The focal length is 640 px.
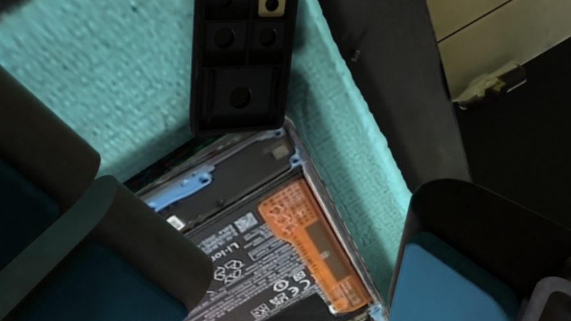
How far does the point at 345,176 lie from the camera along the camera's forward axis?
19.8 centimetres

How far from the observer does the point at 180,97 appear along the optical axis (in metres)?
0.156

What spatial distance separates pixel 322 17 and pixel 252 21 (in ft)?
0.074

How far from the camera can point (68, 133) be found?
0.091m

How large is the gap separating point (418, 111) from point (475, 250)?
0.111 meters

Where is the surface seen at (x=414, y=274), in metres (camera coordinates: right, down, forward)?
(0.020, 0.017, 0.098)

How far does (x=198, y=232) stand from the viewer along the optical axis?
17.9cm

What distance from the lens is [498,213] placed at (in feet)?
0.328

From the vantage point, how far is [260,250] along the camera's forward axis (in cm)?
19.4

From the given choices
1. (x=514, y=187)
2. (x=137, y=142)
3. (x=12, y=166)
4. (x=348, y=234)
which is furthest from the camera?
(x=514, y=187)

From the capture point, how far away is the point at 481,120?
1.288 m

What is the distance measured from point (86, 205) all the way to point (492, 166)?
46.67 inches

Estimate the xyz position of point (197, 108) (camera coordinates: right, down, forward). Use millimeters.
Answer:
(-21, -12, 150)

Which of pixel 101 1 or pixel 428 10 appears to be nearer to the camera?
pixel 101 1

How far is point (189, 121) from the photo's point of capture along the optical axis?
0.499 ft

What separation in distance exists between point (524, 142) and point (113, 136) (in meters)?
1.175

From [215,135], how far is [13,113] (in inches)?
3.17

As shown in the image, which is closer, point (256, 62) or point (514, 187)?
point (256, 62)

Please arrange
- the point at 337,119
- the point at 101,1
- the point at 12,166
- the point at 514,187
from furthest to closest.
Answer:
the point at 514,187, the point at 337,119, the point at 101,1, the point at 12,166

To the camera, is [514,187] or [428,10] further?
[514,187]

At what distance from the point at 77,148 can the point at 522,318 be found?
66mm

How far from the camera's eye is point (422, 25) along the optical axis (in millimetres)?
178

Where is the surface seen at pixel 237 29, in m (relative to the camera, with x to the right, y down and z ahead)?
(-0.011, -0.030, 0.146)
